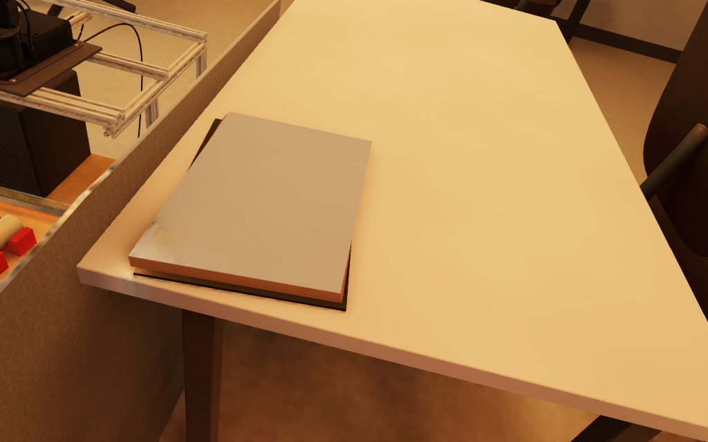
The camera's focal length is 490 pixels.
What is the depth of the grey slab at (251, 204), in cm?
55.6
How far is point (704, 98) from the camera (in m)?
0.97
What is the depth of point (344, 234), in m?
0.56
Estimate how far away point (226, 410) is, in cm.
111.2
